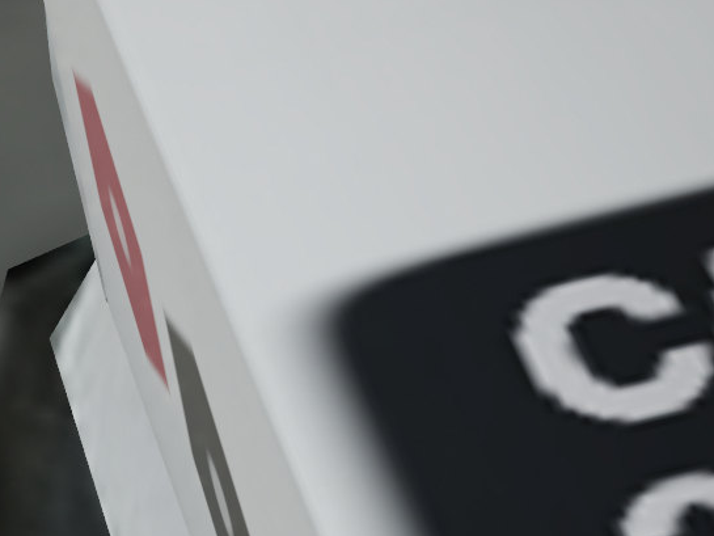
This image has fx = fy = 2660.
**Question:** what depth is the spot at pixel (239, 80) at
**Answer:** About 14.8 cm

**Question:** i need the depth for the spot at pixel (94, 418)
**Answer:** About 25.1 cm

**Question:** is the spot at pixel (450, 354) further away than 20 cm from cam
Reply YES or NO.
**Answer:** NO

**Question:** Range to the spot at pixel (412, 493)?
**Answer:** About 12.0 cm

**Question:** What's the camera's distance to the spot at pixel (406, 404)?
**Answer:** About 12.5 cm

